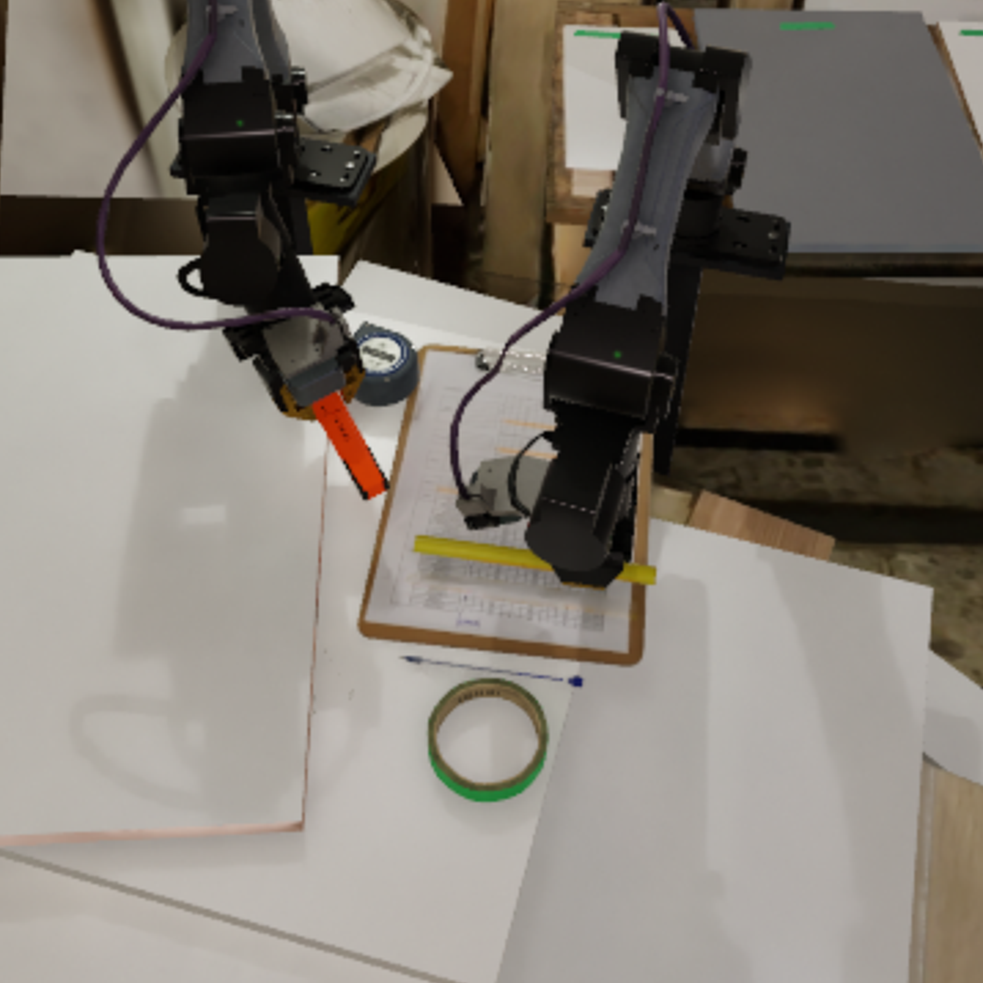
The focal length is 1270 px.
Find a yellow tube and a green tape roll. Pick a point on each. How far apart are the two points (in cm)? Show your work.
Yellow tube: pixel (443, 545), depth ~ 104.2 cm
Green tape roll: pixel (465, 696), depth ~ 96.3 cm
Difference in the image plane ~ 10.4 cm
Depth difference = 104.2 - 96.3 = 7.9 cm
Distance = sqrt(difference in the image plane**2 + depth difference**2) = sqrt(10.4**2 + 7.9**2) = 13.1 cm
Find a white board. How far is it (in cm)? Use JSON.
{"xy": [122, 682], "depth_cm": 94.7}
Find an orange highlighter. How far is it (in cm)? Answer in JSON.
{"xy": [352, 443], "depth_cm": 104.5}
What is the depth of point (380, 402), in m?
1.156
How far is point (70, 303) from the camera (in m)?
1.212
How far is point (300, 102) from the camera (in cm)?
130.5
